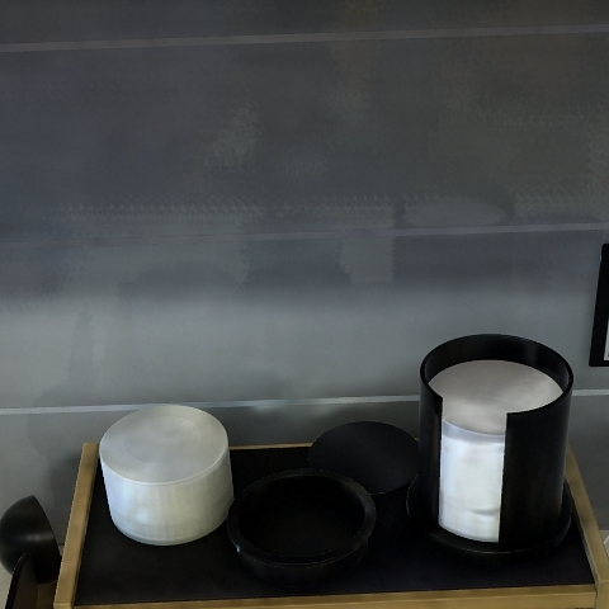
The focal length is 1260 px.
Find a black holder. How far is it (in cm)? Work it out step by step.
Position in the image: (542, 476)
Opposite edges: (489, 565), (491, 333)
Apparent span = √((491 − 489)² + (565 − 333)²) = 232 px
Physical span ≈ 10.8 cm
Distance = focal length × physical span ÷ apparent span = 1260 × 10.8 ÷ 232 = 58.7 cm
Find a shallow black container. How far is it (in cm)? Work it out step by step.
Position in the image: (315, 508)
Opposite edges: (227, 529), (372, 529)
Apparent span = 372 − 227 = 145 px
Physical span ≈ 6.8 cm
Distance = focal length × physical span ÷ apparent span = 1260 × 6.8 ÷ 145 = 59.1 cm
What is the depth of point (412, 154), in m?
0.60
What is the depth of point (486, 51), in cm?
57.5
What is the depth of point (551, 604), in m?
0.57
